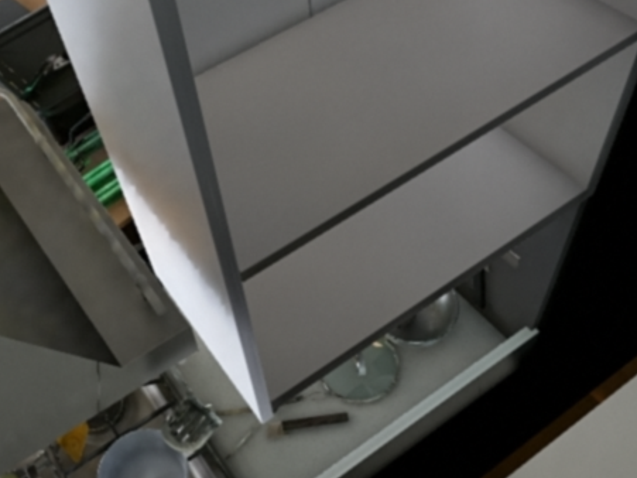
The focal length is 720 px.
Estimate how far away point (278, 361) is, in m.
0.98
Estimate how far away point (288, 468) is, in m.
1.45
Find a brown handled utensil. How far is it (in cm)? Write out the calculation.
Pixel: (278, 427)
Edge pixels: (267, 431), (347, 414)
Span in pixels = √((347 - 267)² + (431 - 414)²) = 82 px
Real span ≈ 17.0 cm
Distance = focal length · real span / span in pixels = 720 · 17.0 / 82 = 149.3 cm
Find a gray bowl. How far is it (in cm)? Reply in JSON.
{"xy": [154, 477], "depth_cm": 141.8}
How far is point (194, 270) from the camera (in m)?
0.83
